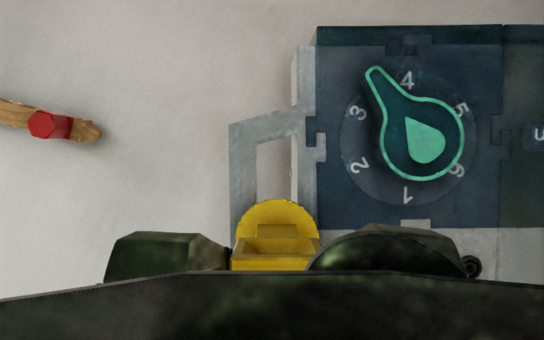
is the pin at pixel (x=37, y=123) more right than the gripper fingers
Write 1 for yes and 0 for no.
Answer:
0
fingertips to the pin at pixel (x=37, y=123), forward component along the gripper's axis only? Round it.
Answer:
0.10 m forward.
